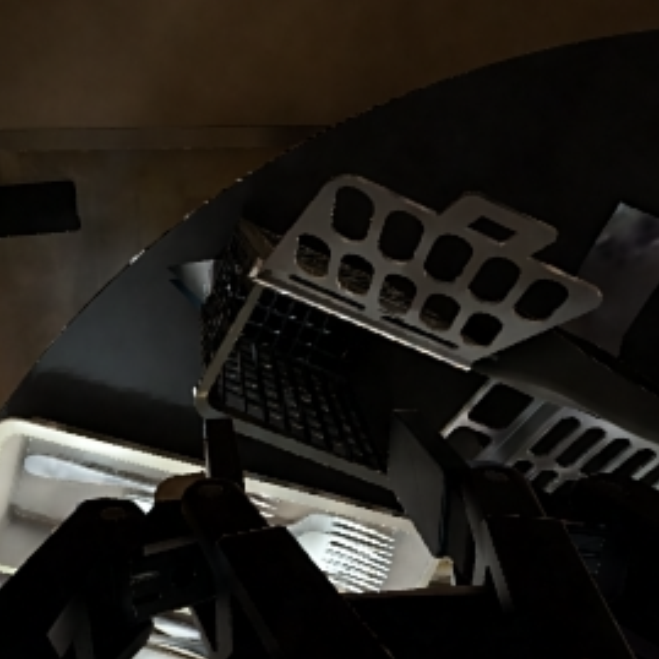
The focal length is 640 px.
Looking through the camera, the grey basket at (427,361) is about 311 millimetres away.
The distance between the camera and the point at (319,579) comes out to 87 millimetres.
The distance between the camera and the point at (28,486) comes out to 377 millimetres.
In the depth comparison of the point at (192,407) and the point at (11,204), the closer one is the point at (192,407).
